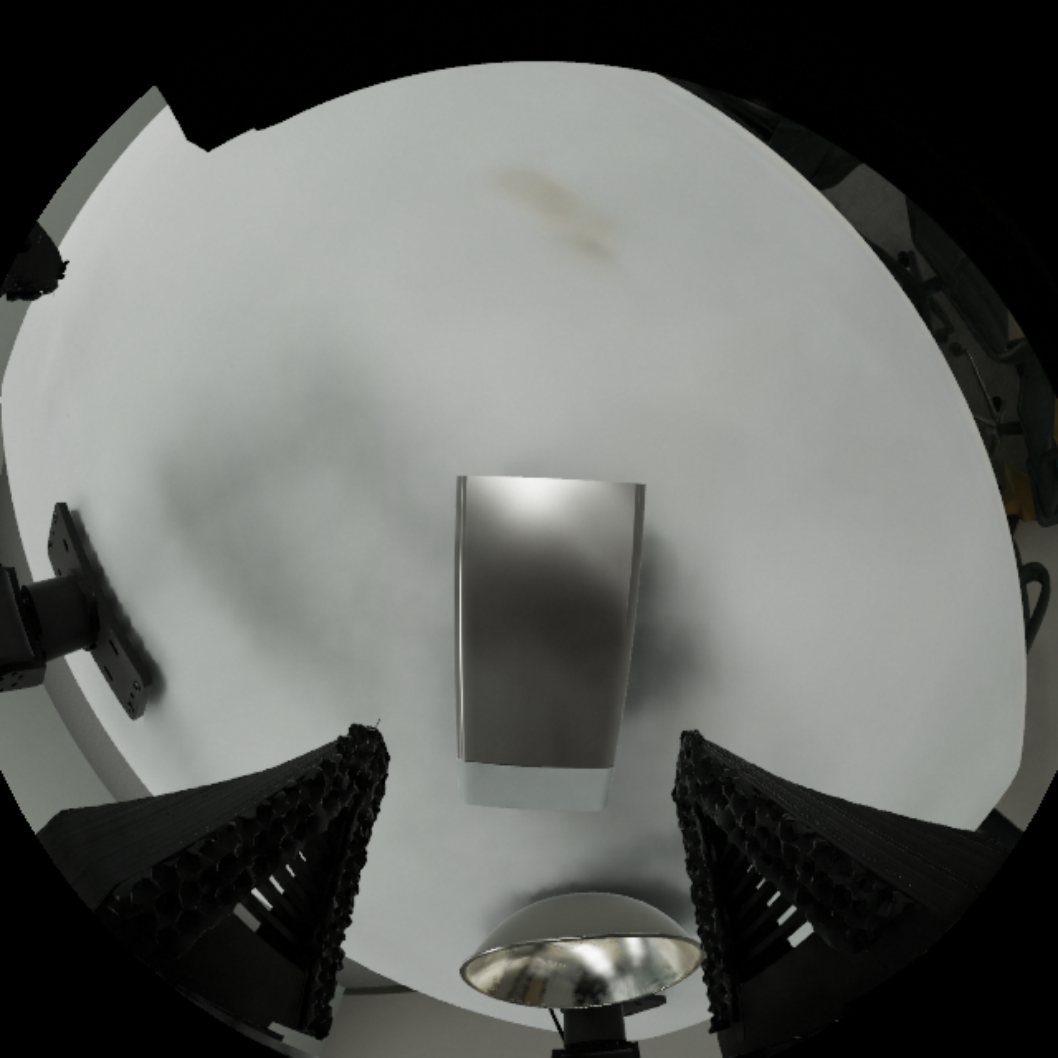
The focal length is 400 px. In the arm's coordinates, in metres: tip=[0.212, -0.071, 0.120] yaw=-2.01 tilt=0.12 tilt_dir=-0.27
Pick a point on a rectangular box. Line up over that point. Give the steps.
Rectangular box: at (533, 794)
Going straight down, the gripper lands at: (534, 687)
Offset right in the picture: about 0.001 m
Offset up in the picture: about -0.048 m
Picture right, in the arm's axes = (cos(yaw), sin(yaw)) = (cos(-2.01), sin(-2.01)) = (-0.425, -0.905)
Picture up, in the arm's axes = (-sin(yaw), cos(yaw)) = (0.905, -0.425)
Move = offset right * picture right + offset up * picture up = 0.001 * (-0.425, -0.905) + (-0.048) * (0.905, -0.425) = (-0.044, 0.019) m
Goal = tip + move = (0.212, -0.071) + (-0.044, 0.019) = (0.168, -0.052) m
Distance to move = sqrt((-0.044)^2 + 0.019^2) = 0.048 m
Lined up before the move (within 0.02 m)? 0.048 >= 0.02, so no
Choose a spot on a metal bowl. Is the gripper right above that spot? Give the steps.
Metal bowl: at (615, 948)
Going straight down, the gripper lands at: (534, 687)
Offset right in the picture: about 0.074 m
Offset up in the picture: about -0.306 m
Picture right, in the arm's axes = (cos(yaw), sin(yaw)) = (cos(-2.01), sin(-2.01)) = (-0.425, -0.905)
Picture up, in the arm's axes = (-sin(yaw), cos(yaw)) = (0.905, -0.425)
Move = offset right * picture right + offset up * picture up = 0.074 * (-0.425, -0.905) + (-0.306) * (0.905, -0.425) = (-0.308, 0.063) m
Goal = tip + move = (0.212, -0.071) + (-0.308, 0.063) = (-0.096, -0.008) m
Distance to move = sqrt((-0.308)^2 + 0.063^2) = 0.314 m
Lined up (within 0.02 m)? 0.314 >= 0.02, so no
